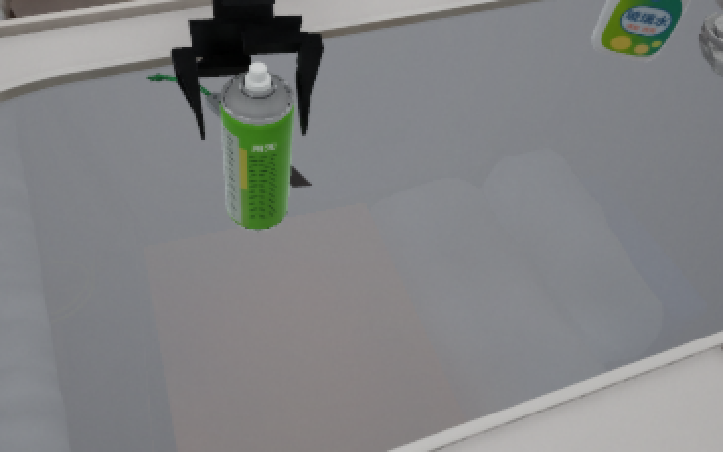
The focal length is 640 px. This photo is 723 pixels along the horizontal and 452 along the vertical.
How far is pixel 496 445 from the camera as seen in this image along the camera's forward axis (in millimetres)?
546

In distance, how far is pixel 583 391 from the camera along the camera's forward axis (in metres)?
0.574

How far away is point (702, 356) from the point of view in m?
0.624

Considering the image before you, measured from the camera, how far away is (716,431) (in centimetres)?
58.2

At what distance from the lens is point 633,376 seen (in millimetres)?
591

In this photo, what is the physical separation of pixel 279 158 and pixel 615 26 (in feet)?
1.745

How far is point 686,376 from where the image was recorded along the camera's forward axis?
60.9 cm

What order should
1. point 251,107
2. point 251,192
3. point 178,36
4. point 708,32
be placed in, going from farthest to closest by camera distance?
point 708,32, point 178,36, point 251,192, point 251,107

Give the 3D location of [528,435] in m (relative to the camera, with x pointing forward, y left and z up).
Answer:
(0.555, -0.138, -0.175)

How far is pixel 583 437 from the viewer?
561 millimetres

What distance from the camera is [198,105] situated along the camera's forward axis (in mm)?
547

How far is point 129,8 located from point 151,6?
0.028 metres

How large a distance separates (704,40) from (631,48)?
0.133 m

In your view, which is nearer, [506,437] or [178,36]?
[506,437]

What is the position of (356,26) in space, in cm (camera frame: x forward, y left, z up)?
(84.7, 0.8, 26.9)

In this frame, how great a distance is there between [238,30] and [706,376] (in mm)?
530

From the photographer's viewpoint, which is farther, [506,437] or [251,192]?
[251,192]

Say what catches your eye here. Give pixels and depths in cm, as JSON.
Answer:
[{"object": "white spray bottle", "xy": [631, 32], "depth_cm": 85.1}, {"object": "green spray can", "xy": [263, 135], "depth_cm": 53.2}]
